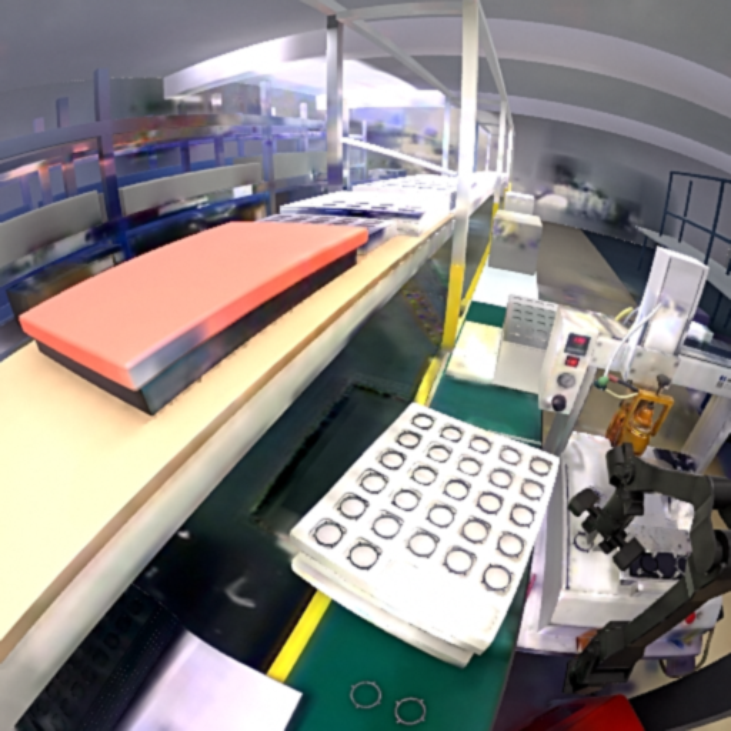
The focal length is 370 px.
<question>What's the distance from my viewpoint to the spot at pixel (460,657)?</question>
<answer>From the lens, the spot at pixel (460,657) is about 0.433 m away.</answer>
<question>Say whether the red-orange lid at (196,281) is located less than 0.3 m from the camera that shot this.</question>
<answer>nope</answer>
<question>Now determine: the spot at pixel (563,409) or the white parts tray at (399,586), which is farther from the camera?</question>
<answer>Between the spot at pixel (563,409) and the white parts tray at (399,586), the object deeper in the scene is the spot at pixel (563,409).</answer>
